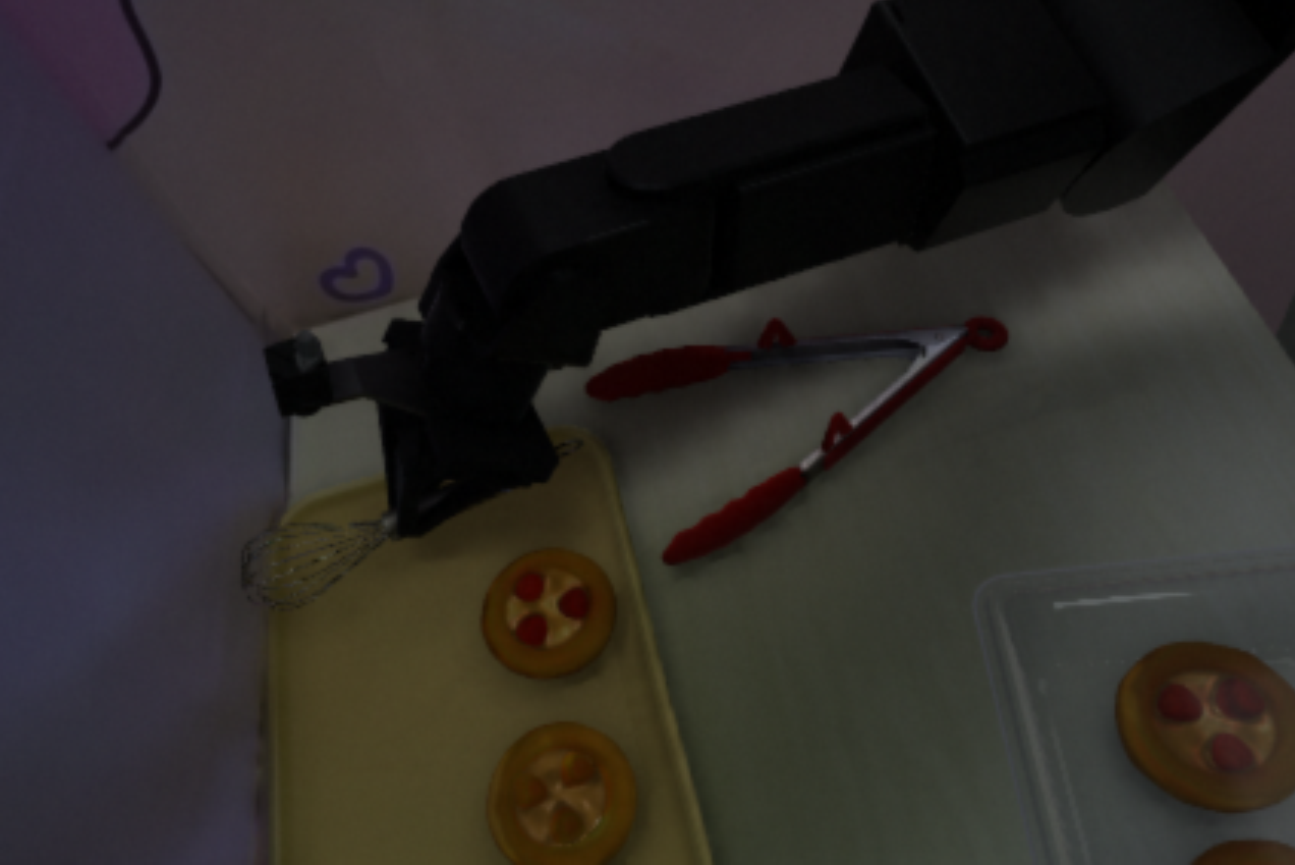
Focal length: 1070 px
- How much jaw opening does the tart at (x=536, y=640) require? (Unit: metres)
= 0.073
- Please tell me the depth of the tart at (x=536, y=640) as seen from the camera. (Unit: metres)
= 0.548
